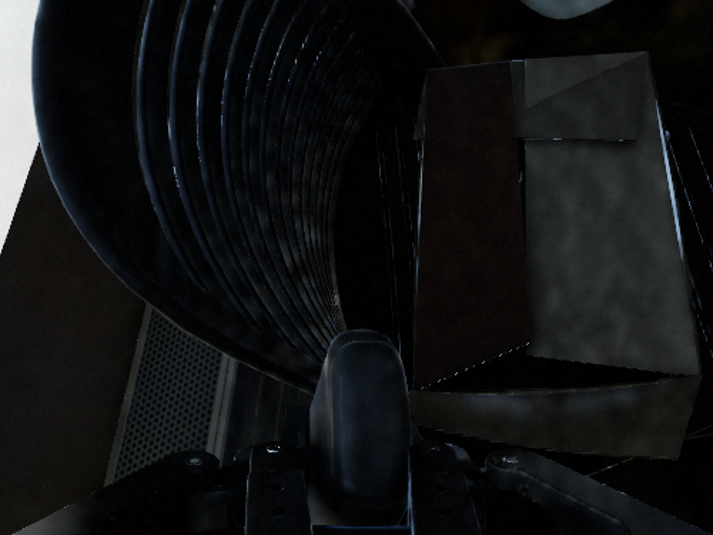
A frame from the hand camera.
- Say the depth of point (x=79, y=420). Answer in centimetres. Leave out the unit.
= 45.8
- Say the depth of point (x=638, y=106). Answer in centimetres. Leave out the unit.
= 53.1
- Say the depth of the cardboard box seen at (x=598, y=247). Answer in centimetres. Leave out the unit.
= 49.0
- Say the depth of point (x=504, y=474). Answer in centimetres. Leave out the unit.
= 12.9
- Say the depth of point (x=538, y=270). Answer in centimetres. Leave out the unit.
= 49.6
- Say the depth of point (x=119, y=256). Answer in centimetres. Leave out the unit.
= 23.3
